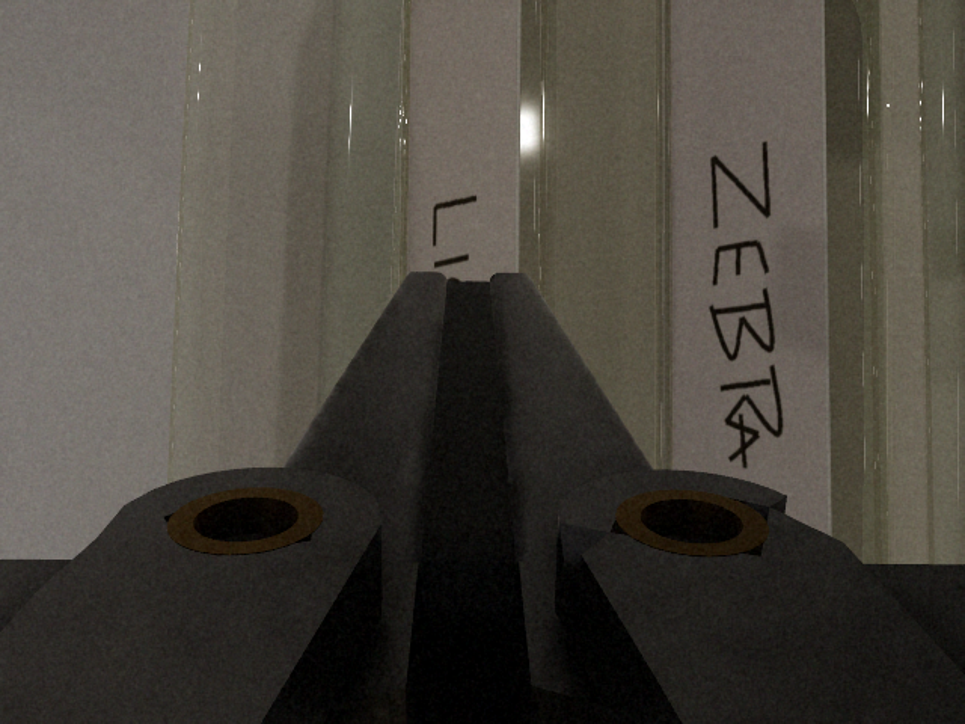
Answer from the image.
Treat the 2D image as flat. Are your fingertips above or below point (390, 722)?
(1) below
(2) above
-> (2)
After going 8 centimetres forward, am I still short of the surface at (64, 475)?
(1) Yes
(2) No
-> (1)
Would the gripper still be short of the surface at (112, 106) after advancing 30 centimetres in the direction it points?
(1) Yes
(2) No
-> (2)
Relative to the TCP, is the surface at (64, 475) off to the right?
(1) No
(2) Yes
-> (1)
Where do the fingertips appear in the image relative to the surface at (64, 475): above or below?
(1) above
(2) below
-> (1)
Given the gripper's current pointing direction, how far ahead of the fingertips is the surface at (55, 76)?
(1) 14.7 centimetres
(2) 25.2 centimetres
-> (1)
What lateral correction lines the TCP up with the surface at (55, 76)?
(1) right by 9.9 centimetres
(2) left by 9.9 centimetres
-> (2)
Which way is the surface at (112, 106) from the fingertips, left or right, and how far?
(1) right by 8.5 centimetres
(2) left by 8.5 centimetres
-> (2)
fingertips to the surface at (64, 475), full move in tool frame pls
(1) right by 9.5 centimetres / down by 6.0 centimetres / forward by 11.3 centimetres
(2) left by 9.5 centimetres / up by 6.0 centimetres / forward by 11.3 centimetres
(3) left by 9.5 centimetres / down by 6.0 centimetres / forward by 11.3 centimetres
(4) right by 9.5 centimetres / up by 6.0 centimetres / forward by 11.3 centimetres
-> (3)
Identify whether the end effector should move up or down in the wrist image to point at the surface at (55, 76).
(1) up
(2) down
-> (1)
